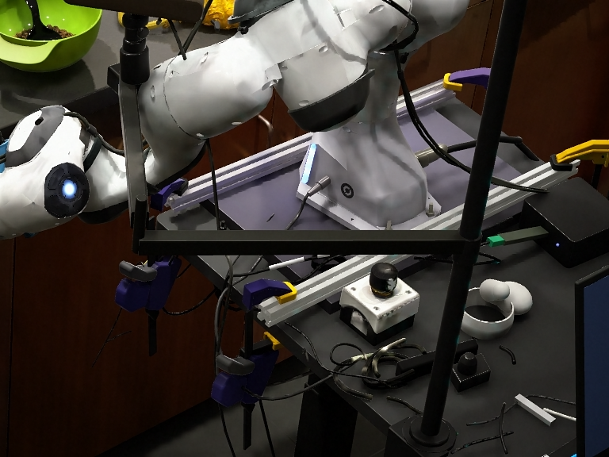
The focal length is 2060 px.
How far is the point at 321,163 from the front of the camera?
2.98 meters

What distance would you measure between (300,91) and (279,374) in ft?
4.90

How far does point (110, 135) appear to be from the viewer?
10.351 feet

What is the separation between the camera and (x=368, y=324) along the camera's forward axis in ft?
9.18

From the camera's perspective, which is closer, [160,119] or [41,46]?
[160,119]

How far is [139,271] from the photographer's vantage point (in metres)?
2.92

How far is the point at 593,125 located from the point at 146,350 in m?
1.10

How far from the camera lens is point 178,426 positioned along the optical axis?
3.81 meters

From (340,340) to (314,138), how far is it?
33.0 cm

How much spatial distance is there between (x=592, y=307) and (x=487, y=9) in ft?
4.31

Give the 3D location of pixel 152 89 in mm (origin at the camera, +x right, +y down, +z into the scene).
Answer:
(-188, -173, 2557)

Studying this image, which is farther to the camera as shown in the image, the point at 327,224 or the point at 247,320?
the point at 327,224

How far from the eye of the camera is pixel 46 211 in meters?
2.63

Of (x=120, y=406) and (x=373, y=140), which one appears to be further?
(x=120, y=406)

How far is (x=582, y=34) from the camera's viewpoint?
12.781ft

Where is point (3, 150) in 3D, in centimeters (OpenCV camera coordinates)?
(-40.8, -10.6, 279.7)

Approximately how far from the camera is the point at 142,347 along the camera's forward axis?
352.6cm
